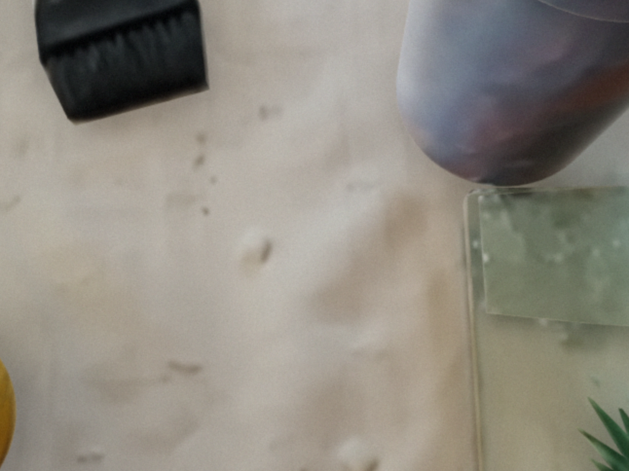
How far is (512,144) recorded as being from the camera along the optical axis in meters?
0.151

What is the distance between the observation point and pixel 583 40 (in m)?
0.107

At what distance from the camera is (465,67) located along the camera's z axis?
0.131m

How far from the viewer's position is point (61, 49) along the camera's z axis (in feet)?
0.641

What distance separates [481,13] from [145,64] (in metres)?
0.120

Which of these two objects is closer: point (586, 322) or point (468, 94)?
point (468, 94)

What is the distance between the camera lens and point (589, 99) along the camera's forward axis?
0.410 ft

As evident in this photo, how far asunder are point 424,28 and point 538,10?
37 mm

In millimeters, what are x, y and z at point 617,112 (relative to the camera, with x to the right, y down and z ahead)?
(76, -31, 138)

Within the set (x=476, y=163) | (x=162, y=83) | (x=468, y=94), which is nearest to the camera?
(x=468, y=94)

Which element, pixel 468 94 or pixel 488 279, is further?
pixel 488 279

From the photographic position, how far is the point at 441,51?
13.5 centimetres

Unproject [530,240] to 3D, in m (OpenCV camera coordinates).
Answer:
(0.069, 0.002, 0.176)

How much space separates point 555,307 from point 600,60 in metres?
0.086

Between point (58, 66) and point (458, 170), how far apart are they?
13.7 cm

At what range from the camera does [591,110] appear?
13.1cm

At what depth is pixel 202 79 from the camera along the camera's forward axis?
191 mm

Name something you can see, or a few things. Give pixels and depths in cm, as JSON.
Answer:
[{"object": "black brush", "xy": [95, 32], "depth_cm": 19.6}]
